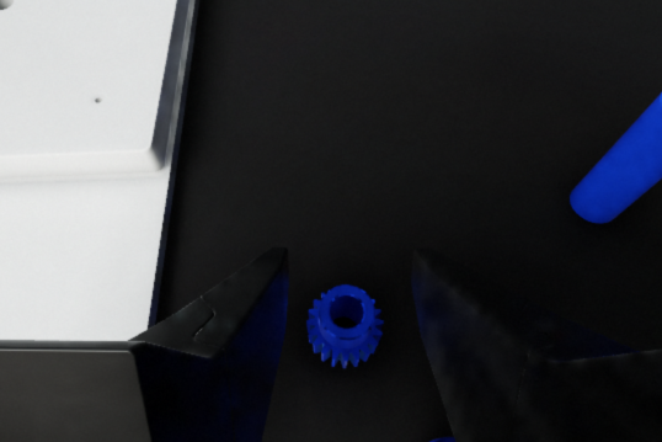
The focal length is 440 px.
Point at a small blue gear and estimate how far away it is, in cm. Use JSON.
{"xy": [323, 335], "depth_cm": 12.6}
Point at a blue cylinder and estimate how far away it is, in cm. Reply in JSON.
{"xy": [658, 153], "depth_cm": 12.0}
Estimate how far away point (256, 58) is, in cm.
19.7
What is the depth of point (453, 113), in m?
0.179
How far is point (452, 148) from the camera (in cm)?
17.1
